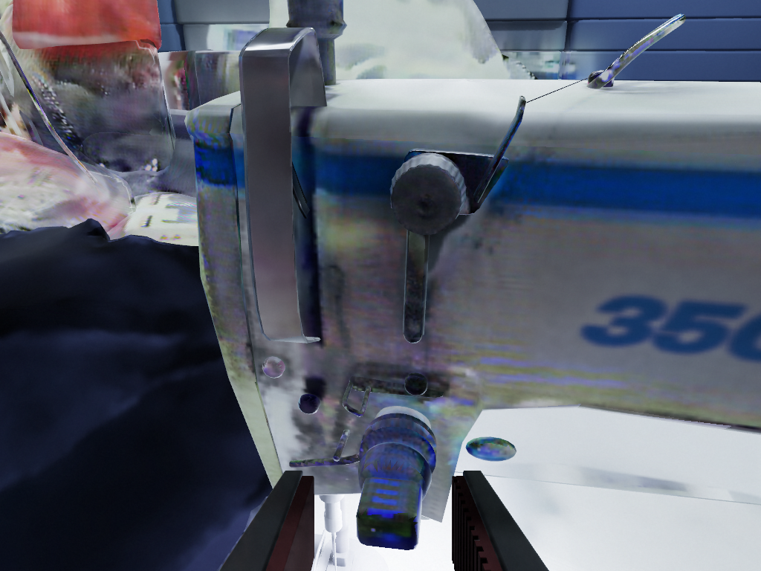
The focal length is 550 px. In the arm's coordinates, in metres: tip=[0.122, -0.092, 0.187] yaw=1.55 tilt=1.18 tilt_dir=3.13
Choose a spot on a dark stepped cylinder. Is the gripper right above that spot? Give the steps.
Dark stepped cylinder: pixel (393, 499)
Where the gripper would land: below the picture
Offset right in the picture: about 0.003 m
Offset up in the picture: about 0.010 m
Picture right, in the arm's axes = (cos(yaw), sin(yaw)) = (cos(1.55), sin(1.55)) = (0.021, 1.000)
Picture up, in the arm's axes = (-sin(yaw), cos(yaw)) = (-1.000, 0.021)
Move = offset right * picture right + offset up * picture up = 0.003 * (0.021, 1.000) + 0.010 * (-1.000, 0.021) = (-0.010, 0.003) m
Goal = tip + move = (0.122, -0.092) + (-0.010, 0.003) = (0.112, -0.089) m
Length of the move = sqrt((-0.010)^2 + 0.003^2) = 0.010 m
Lined up (within 0.02 m)? 0.010 < 0.02, so yes
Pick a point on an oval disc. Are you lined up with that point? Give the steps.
Oval disc: pixel (483, 448)
Where the gripper would land: below the picture
Offset right in the picture: about 0.033 m
Offset up in the picture: about 0.043 m
Picture right, in the arm's axes = (cos(yaw), sin(yaw)) = (cos(1.55), sin(1.55)) = (0.021, 1.000)
Picture up, in the arm's axes = (-sin(yaw), cos(yaw)) = (-1.000, 0.021)
Move = offset right * picture right + offset up * picture up = 0.033 * (0.021, 1.000) + 0.043 * (-1.000, 0.021) = (-0.042, 0.034) m
Goal = tip + move = (0.122, -0.092) + (-0.042, 0.034) = (0.080, -0.058) m
Length of the move = sqrt((-0.042)^2 + 0.034^2) = 0.054 m
Lined up (within 0.02 m)? 0.054 >= 0.02, so no
